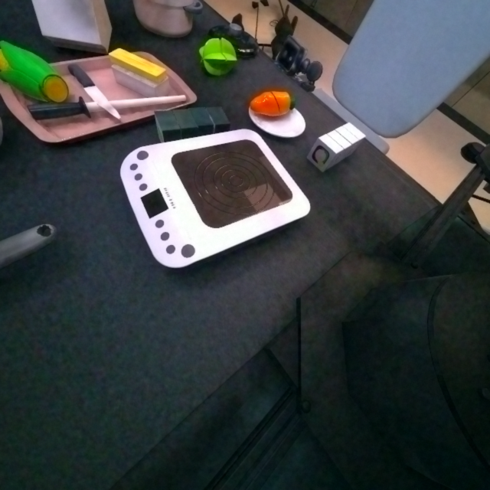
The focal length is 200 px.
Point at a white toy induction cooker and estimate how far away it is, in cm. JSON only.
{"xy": [178, 201], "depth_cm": 20.2}
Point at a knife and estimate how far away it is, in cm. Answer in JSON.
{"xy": [83, 76], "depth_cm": 27.4}
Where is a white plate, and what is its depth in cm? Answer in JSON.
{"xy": [282, 129], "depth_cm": 34.1}
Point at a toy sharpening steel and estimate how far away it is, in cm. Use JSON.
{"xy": [39, 114], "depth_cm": 23.1}
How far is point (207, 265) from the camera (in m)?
0.21
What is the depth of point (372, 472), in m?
0.14
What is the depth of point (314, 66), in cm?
40.5
